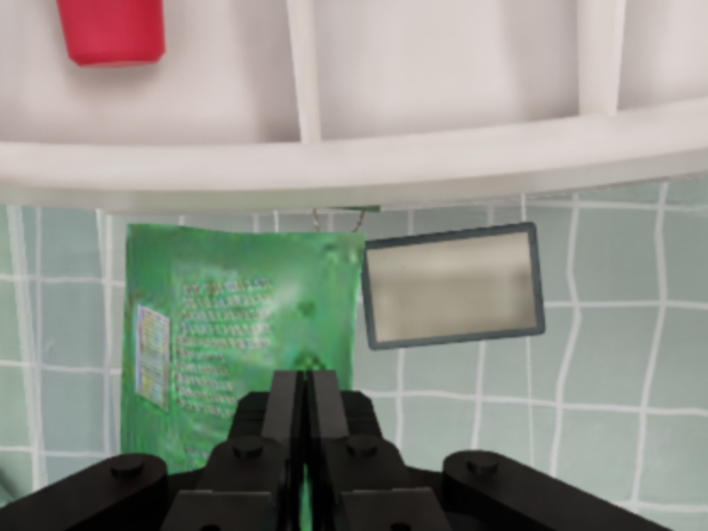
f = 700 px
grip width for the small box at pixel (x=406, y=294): 3.3 cm
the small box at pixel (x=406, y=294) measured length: 5.1 cm
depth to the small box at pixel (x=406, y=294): 20.4 cm
